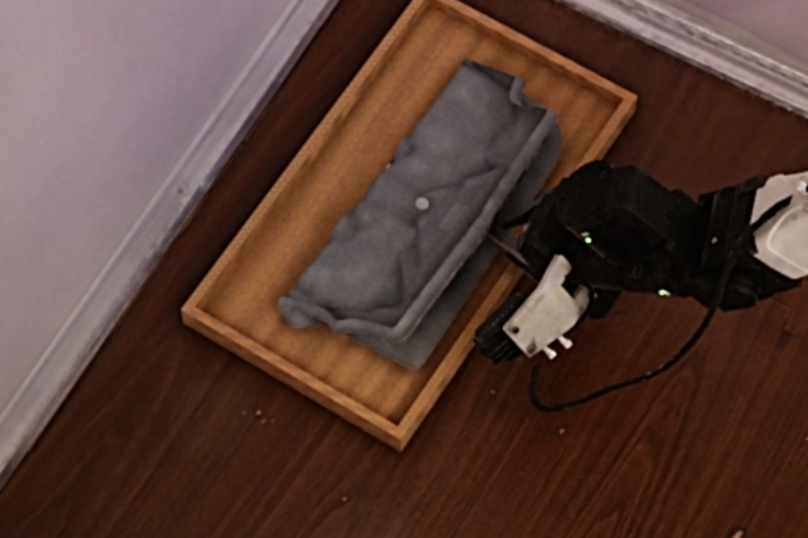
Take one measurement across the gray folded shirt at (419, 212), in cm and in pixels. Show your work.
Physical size ≈ 11.8 cm
Edges: (375, 179), (488, 265)
Apparent size = √((488 − 375)² + (265 − 179)²) = 142 px
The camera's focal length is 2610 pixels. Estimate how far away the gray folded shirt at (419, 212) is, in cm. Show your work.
Distance = focal length × physical size ÷ apparent size = 2610 × 11.8 ÷ 142 = 216.9 cm
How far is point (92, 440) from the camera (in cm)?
208.4
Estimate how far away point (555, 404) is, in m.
2.09
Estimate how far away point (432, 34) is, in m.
2.25
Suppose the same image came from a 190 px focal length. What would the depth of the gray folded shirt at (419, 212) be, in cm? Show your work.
Distance = focal length × physical size ÷ apparent size = 190 × 11.8 ÷ 142 = 15.8 cm
